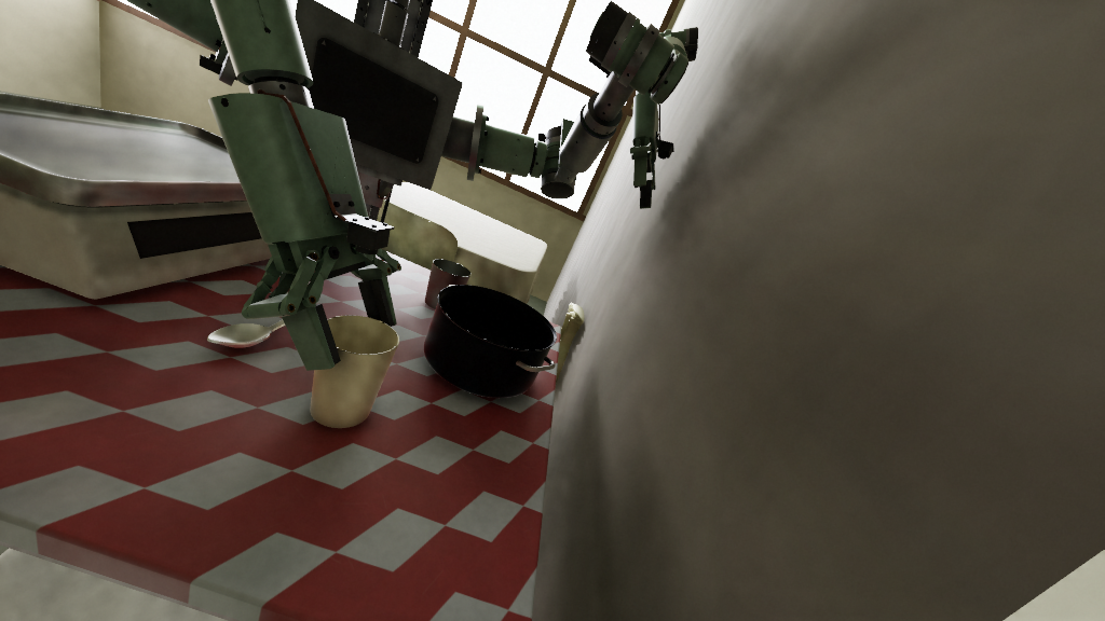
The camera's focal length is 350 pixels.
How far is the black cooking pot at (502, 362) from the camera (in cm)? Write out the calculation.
Real size ≈ 17.1 cm
Edge pixels: (429, 326), (554, 363)
Size in pixels = √((554 - 429)² + (363 - 326)²) = 130 px
Distance = focal length · real size / size in pixels = 350 · 17.1 / 130 = 46.0 cm
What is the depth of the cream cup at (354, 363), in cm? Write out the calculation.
Real size ≈ 10.6 cm
Edge pixels: (338, 427), (366, 317)
Size in pixels = √((366 - 338)² + (427 - 317)²) = 114 px
Distance = focal length · real size / size in pixels = 350 · 10.6 / 114 = 32.5 cm
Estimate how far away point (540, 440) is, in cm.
43.0
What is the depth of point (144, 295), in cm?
37.4
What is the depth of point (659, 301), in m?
0.524
